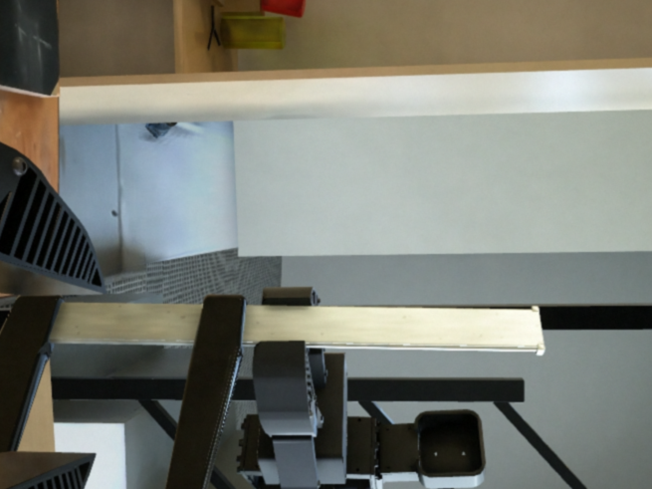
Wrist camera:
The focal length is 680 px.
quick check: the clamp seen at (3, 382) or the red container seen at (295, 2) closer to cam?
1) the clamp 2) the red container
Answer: 1
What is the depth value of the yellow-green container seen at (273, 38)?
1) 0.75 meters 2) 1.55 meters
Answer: 2
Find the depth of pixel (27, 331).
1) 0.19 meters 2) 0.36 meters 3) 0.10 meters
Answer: 2
